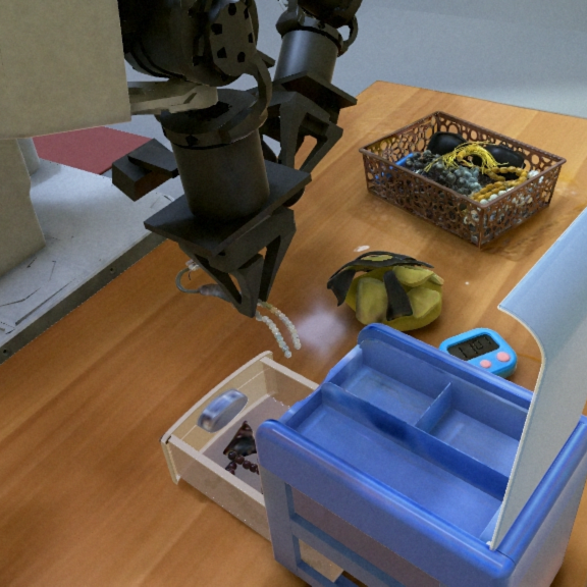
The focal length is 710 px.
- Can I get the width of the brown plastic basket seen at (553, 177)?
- Roughly 24.2 cm
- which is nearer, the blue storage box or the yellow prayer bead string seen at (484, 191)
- The blue storage box
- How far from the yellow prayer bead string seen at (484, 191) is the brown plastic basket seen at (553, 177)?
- Roughly 8.8 cm
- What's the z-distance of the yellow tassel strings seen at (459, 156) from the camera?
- Roughly 95.4 cm
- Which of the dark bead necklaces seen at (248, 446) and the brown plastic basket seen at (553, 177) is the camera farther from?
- The brown plastic basket
